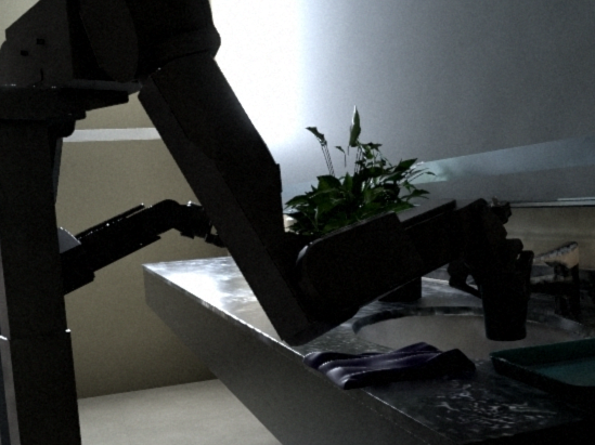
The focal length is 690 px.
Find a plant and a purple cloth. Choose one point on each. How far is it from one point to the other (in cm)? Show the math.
Plant: pixel (343, 199), depth ≈ 160.3 cm
Purple cloth: pixel (428, 360), depth ≈ 86.9 cm
Difference across the image ≈ 28.8 cm
Depth difference = 160.3 − 86.9 = 73.4 cm
Straight-line distance = √(difference across the image² + depth difference²) = √(28.8² + 73.4²) = 78.8 cm
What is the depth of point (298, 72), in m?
2.559
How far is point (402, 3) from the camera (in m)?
1.766
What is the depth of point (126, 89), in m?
0.907
